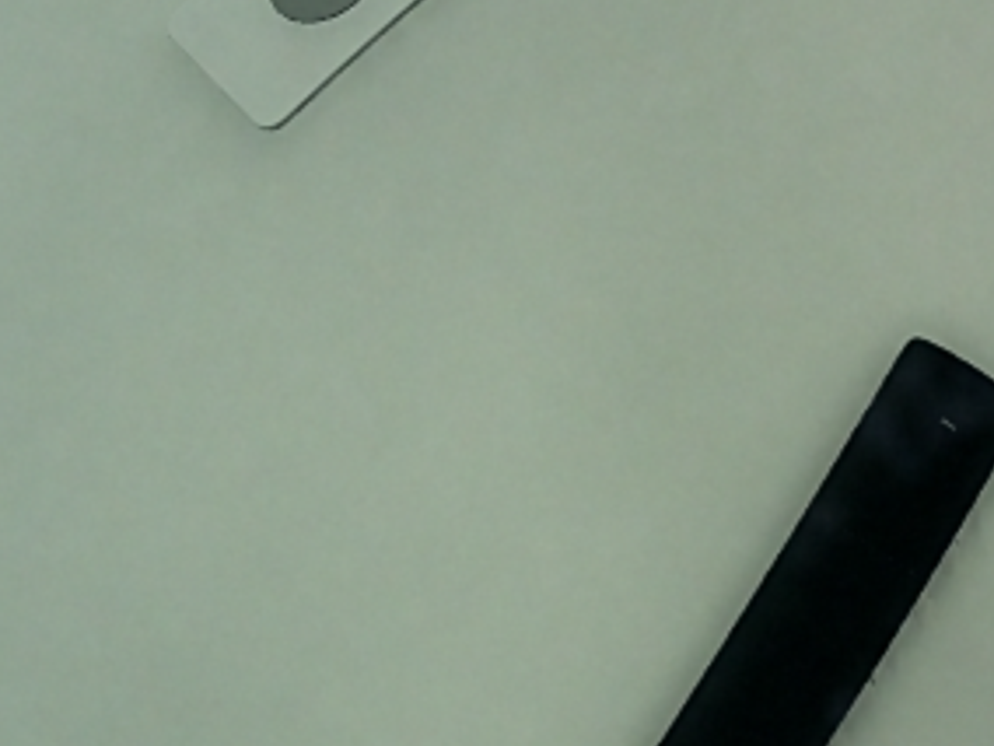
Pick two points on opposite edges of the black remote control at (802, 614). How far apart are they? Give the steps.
True size ~ 3.5 cm
Endpoints: (756, 586), (878, 662)
Size in the image = sqrt((878 - 756)**2 + (662 - 586)**2) = 144 px
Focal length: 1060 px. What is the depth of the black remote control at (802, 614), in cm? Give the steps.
Distance = focal length * true size / size in the image = 1060 * 3.5 / 144 = 25.8 cm
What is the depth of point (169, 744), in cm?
27.0
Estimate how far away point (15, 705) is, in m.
0.273
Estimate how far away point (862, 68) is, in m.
0.266
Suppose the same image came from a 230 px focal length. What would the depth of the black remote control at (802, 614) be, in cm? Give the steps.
Distance = focal length * true size / size in the image = 230 * 3.5 / 144 = 5.6 cm
